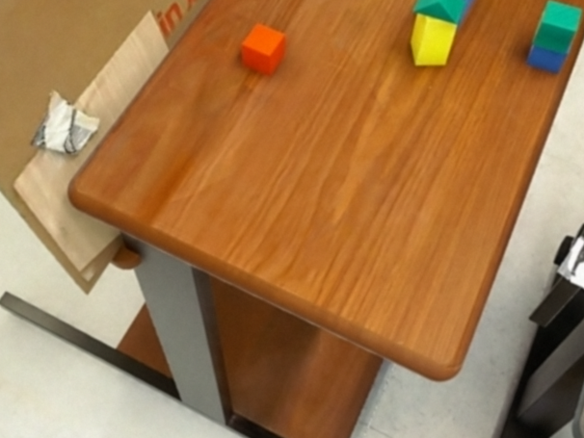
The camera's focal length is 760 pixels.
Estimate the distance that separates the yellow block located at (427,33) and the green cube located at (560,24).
111 millimeters
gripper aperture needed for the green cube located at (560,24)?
35 millimeters
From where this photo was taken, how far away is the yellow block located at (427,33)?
670 millimeters
